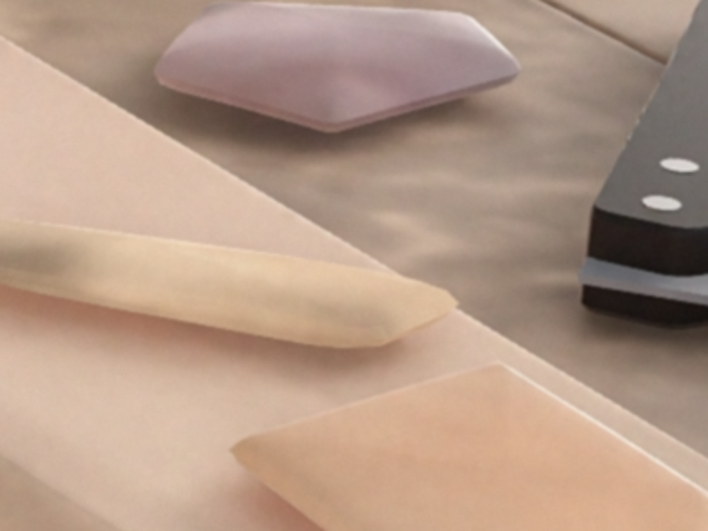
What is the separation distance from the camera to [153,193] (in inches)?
15.43

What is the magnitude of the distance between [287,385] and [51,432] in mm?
24

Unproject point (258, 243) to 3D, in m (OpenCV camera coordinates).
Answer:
(-0.009, -0.002, 0.380)

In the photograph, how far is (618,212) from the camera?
1.514ft

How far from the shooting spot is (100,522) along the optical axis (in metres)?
0.317

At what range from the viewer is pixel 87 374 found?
1.135 feet

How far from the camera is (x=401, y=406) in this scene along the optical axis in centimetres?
32.9

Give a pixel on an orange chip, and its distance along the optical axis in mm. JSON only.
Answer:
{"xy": [433, 477], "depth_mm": 314}

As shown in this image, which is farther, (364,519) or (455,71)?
(455,71)

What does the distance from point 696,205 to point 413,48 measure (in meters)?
0.078

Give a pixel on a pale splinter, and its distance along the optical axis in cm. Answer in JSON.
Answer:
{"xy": [49, 267], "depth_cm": 35.7}

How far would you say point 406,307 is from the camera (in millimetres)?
354

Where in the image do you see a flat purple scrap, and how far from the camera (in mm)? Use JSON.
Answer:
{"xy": [288, 51], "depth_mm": 527}

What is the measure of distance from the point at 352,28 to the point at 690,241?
0.093 meters

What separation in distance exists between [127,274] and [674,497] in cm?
6.4

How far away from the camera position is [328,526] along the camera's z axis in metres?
0.310

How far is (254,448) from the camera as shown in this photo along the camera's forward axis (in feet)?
1.053

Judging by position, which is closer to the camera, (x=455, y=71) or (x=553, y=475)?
(x=553, y=475)

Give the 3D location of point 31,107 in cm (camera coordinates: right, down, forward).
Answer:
(-3.4, -1.7, 41.4)
